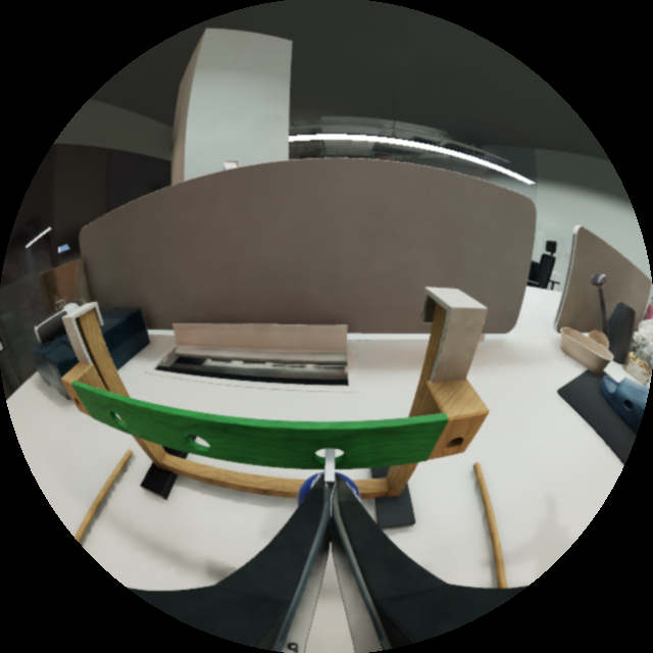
- What's the depth to the compartment lid at (307, 343)?
a) 25 cm
b) 41 cm
- b
- The rounded cylinder at (69, 309) from the beige oval container at (575, 351), distance?
a) 536 cm
b) 257 cm
c) 1119 cm
d) 123 cm
- d
- What's the distance to the black mat at (572, 390) from the camera position?
a) 16 cm
b) 24 cm
c) 35 cm
d) 11 cm
- b
- How far away from the viewer does the spot at (244, 431) sit?
a) 17 cm
b) 8 cm
c) 5 cm
d) 12 cm
- b
- Identify whichever of the pole at (478, 466) and the rounded cylinder at (69, 309) lies farther from the camera.
a) the pole
b) the rounded cylinder
- b
- What's the camera depth reading for the spot at (189, 520)?
a) 13 cm
b) 107 cm
c) 26 cm
d) 53 cm
- a
